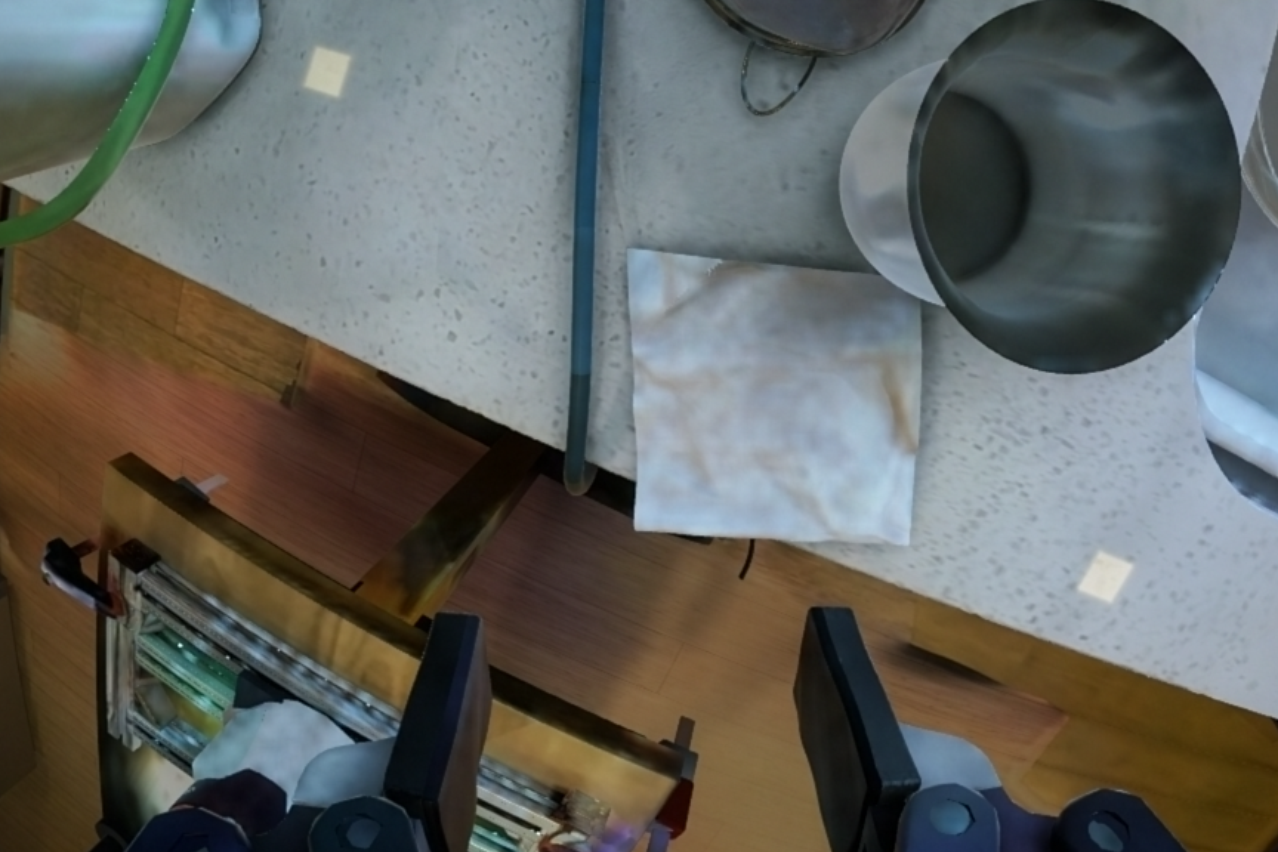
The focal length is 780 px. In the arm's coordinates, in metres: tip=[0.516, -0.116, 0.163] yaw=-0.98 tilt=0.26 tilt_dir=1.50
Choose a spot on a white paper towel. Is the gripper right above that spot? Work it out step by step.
White paper towel: pixel (762, 376)
Where the gripper would land: (729, 367)
Gap right in the picture: about 0.014 m
Gap up in the picture: about -0.004 m
Picture right, in the arm's axes = (cos(yaw), sin(yaw)) = (cos(-0.98), sin(-0.98)) = (0.557, -0.830)
Picture up, in the arm's axes = (-sin(yaw), cos(yaw)) = (0.830, 0.557)
Move = gap right * picture right + gap up * picture up = 0.014 * (0.557, -0.830) + (-0.004) * (0.830, 0.557) = (0.004, -0.014) m
Target = tip + move = (0.516, -0.116) + (0.004, -0.014) = (0.520, -0.130) m
Distance to move = sqrt(0.004^2 + (-0.014)^2) = 0.015 m
Lined up (within 0.02 m)? 0.015 < 0.02, so yes
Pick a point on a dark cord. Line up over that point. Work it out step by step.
Dark cord: pixel (582, 343)
Where the gripper would land: (729, 367)
Gap right in the picture: about -0.056 m
Gap up in the picture: about 0.011 m
Picture right, in the arm's axes = (cos(yaw), sin(yaw)) = (cos(-0.98), sin(-0.98)) = (0.557, -0.830)
Picture up, in the arm's axes = (-sin(yaw), cos(yaw)) = (0.830, 0.557)
Move = gap right * picture right + gap up * picture up = -0.056 * (0.557, -0.830) + 0.011 * (0.830, 0.557) = (-0.022, 0.053) m
Target = tip + move = (0.516, -0.116) + (-0.022, 0.053) = (0.494, -0.063) m
Distance to move = sqrt((-0.022)^2 + 0.053^2) = 0.057 m
Lined up already (within 0.02 m)? 0.057 >= 0.02, so no
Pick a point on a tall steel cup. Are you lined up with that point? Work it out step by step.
Tall steel cup: pixel (1090, 255)
Where the gripper would land: (729, 367)
Gap right in the picture: about 0.118 m
Gap up in the picture: about 0.057 m
Picture right, in the arm's axes = (cos(yaw), sin(yaw)) = (cos(-0.98), sin(-0.98)) = (0.557, -0.830)
Picture up, in the arm's axes = (-sin(yaw), cos(yaw)) = (0.830, 0.557)
Move = gap right * picture right + gap up * picture up = 0.118 * (0.557, -0.830) + 0.057 * (0.830, 0.557) = (0.113, -0.066) m
Target = tip + move = (0.516, -0.116) + (0.113, -0.066) = (0.629, -0.182) m
Distance to move = sqrt(0.113^2 + (-0.066)^2) = 0.131 m
Lined up (within 0.02 m)? 0.131 >= 0.02, so no
